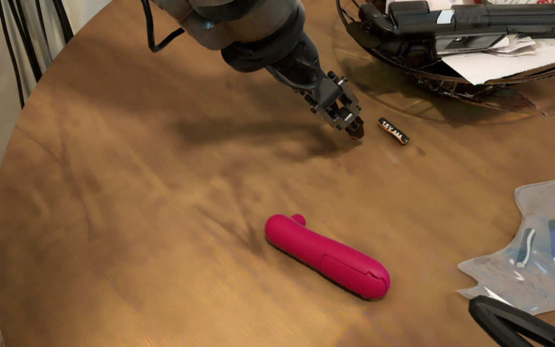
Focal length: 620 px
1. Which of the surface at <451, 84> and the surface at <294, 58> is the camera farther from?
the surface at <451, 84>
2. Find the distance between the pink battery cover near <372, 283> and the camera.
540 millimetres
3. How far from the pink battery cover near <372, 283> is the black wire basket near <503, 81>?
241 millimetres
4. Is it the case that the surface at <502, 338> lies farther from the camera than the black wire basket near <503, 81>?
no
